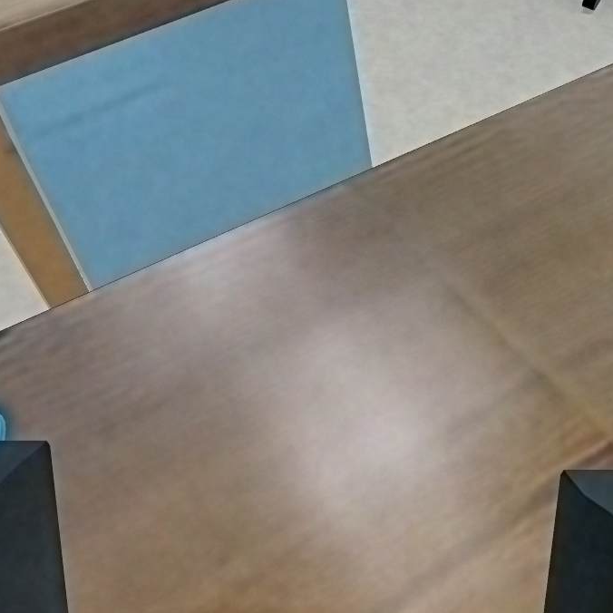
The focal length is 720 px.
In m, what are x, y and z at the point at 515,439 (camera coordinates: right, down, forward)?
(0.070, 0.044, 0.239)

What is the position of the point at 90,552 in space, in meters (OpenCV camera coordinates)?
(-0.067, 0.077, 0.220)

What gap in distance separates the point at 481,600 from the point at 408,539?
0.027 m

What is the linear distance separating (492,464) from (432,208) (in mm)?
108

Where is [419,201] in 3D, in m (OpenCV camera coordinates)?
(0.045, -0.042, 0.293)

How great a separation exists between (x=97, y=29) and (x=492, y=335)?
163mm

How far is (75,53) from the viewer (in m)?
0.213

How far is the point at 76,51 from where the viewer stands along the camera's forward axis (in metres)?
0.213

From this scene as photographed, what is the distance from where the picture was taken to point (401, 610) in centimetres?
21.0

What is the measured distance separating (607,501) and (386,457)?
177 millimetres

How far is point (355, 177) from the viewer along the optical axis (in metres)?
0.300

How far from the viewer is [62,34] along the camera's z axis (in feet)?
0.677

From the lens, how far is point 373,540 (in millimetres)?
221

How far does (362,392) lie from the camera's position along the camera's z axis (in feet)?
0.815

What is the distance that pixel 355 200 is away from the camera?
0.963 ft

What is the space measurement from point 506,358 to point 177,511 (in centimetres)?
12.5

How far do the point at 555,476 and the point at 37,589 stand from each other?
19.8 centimetres

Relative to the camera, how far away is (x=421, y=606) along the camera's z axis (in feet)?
0.691
